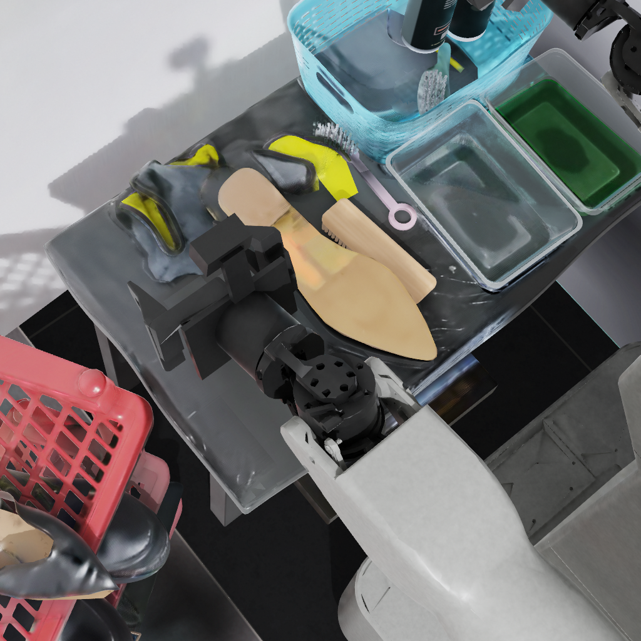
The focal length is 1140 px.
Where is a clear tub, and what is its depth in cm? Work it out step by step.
Position in the image: (462, 176)
Edges: (429, 128), (538, 259)
Size in the image = √((538 - 429)² + (259 - 128)²) = 170 px
True size ≈ 18.5 cm
Distance = focal length × true size / size in the image = 1140 × 18.5 / 170 = 124.1 cm
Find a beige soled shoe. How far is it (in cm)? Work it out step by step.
Position in the image: (374, 297)
Edges: (218, 196), (435, 358)
Size in the image = √((435 - 218)² + (358 - 196)²) = 271 px
True size ≈ 27.0 cm
Distance = focal length × true size / size in the image = 1140 × 27.0 / 271 = 113.6 cm
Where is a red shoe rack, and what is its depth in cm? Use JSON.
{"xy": [112, 449], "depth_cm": 110.3}
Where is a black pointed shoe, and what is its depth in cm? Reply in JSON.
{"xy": [48, 559], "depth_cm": 101.1}
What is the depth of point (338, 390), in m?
0.820
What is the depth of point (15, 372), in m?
1.096
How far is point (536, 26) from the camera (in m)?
1.278
